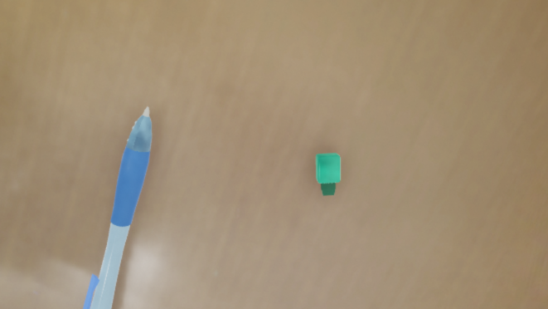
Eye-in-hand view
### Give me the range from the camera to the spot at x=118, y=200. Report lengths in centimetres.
14.2 cm, roughly.

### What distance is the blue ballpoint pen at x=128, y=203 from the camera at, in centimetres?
14.3 cm, roughly.

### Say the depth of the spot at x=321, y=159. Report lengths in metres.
Around 0.148 m.

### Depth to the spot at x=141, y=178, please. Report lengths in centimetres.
About 14.2 cm.

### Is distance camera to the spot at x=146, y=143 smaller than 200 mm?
Yes.

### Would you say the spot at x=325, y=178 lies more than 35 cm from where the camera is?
No.

